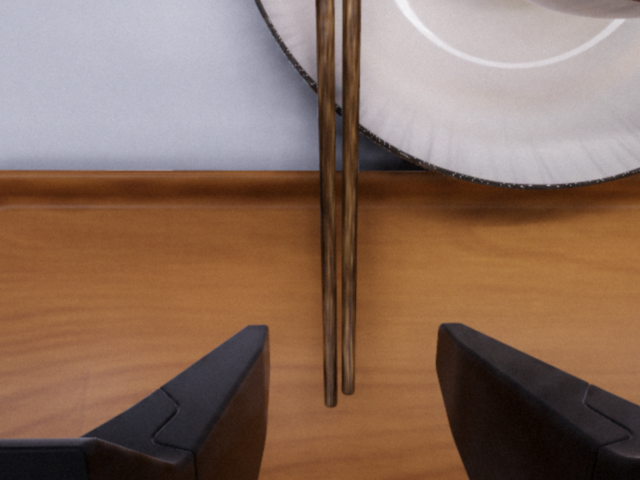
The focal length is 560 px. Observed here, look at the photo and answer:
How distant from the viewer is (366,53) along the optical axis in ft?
0.579

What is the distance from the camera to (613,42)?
18.5 centimetres

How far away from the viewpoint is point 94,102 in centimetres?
18.4

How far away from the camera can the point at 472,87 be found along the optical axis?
0.183 m

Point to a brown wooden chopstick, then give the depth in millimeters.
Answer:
(350, 232), 156 millimeters

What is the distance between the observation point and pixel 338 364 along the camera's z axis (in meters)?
0.192

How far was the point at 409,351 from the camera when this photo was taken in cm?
19.3

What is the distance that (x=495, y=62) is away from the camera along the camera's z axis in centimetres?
18.4

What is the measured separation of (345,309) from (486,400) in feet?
0.245

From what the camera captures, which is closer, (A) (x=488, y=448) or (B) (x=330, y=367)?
(A) (x=488, y=448)

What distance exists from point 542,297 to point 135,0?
0.550ft

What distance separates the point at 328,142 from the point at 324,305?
0.045 meters

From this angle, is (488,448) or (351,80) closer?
(488,448)

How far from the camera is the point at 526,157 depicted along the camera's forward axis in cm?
17.1

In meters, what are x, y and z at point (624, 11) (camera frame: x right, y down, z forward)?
(0.069, -0.052, 0.131)

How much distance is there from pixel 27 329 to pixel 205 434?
5.87 inches

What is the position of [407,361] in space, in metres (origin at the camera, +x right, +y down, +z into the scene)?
(0.030, 0.042, 0.193)

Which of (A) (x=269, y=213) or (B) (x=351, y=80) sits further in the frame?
(A) (x=269, y=213)
